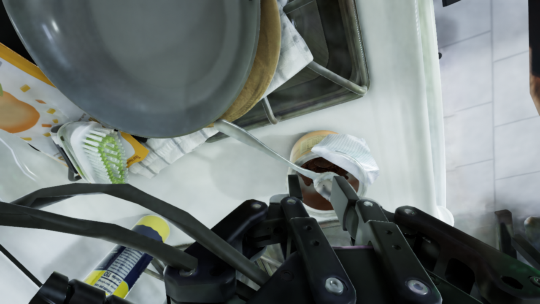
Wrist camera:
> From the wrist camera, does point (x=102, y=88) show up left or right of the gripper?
From what I can see, left.
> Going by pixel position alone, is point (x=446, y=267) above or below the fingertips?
Point (x=446, y=267) appears below the fingertips in the image.
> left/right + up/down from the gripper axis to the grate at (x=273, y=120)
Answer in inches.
It's 1.1 inches left and 1.4 inches up in the gripper's frame.
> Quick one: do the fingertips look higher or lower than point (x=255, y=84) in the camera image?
The fingertips are lower in the camera image.
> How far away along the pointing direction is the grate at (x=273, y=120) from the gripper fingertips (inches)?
4.0 inches along the approach axis.
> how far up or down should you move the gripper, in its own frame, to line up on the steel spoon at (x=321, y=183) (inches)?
Go 1.3 inches down.
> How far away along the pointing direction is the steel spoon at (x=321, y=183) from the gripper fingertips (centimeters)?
Around 8.6 centimeters forward.
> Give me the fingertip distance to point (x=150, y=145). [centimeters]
22.0 centimeters away.
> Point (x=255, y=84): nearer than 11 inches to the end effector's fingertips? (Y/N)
Y
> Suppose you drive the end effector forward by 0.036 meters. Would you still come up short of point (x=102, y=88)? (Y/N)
Y
